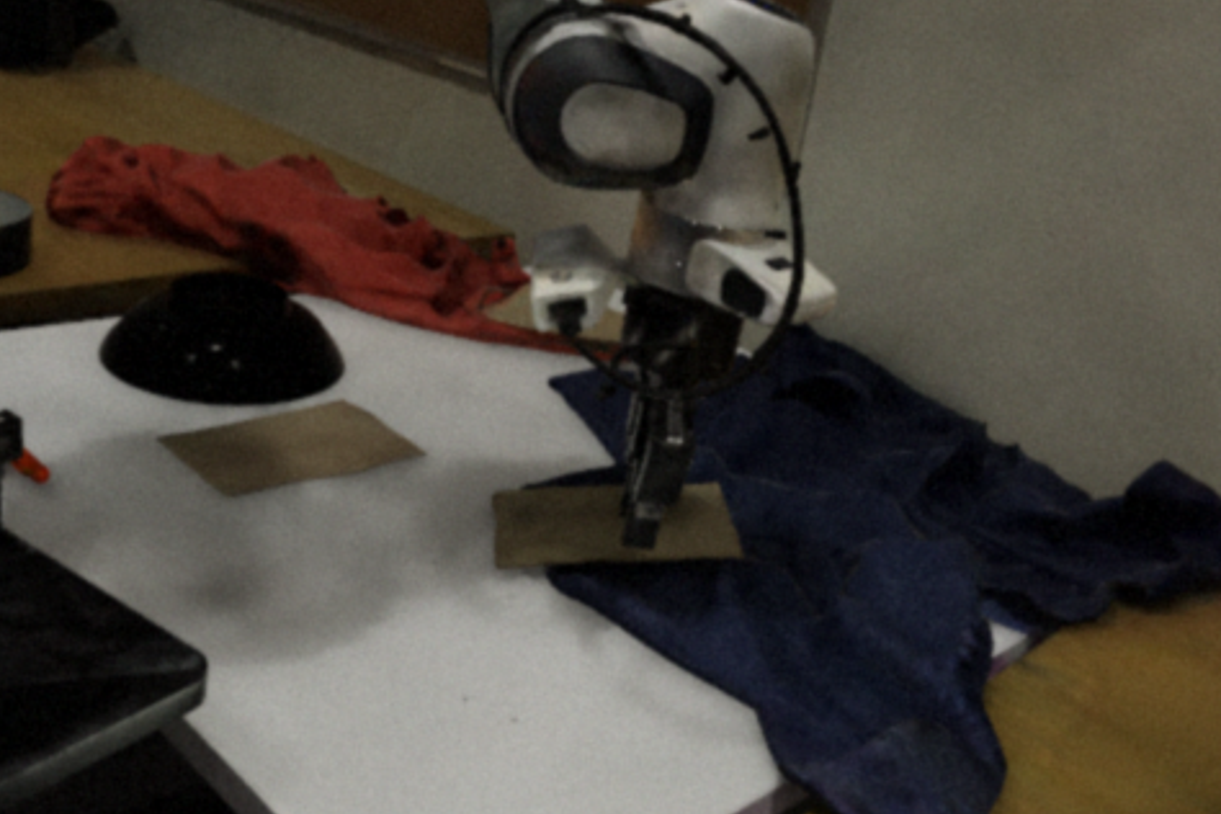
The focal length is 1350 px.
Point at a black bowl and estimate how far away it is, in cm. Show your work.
Position in the image: (209, 338)
Edges: (103, 340), (334, 340)
Span in the image = 334 - 103 = 231 px
Actual span ~ 18.4 cm
Depth = focal length * actual span / span in the image = 1350 * 18.4 / 231 = 107.5 cm
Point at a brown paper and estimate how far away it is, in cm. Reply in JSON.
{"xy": [217, 452], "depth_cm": 99.5}
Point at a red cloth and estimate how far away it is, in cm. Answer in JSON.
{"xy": [297, 204], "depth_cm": 135.4}
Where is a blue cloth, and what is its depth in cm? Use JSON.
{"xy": [866, 689], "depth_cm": 83.5}
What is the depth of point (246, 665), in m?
0.769
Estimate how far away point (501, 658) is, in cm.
82.2
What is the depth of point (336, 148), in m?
1.877
